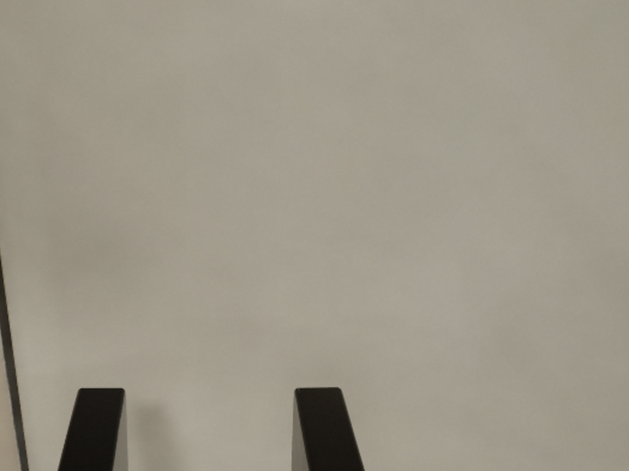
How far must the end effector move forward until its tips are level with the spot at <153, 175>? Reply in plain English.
The axial distance from the jaws to the spot at <153, 175> is 2.4cm.
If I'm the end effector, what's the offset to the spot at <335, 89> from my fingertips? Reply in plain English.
Measured from the fingertips in the gripper frame, the spot at <335, 89> lies 1.8cm right, 5.5cm up and 0.6cm forward.
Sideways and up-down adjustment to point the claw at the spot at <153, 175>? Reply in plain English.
In the wrist camera view, aligning the jaws with the spot at <153, 175> takes a move of 0.9cm left and 3.8cm up.
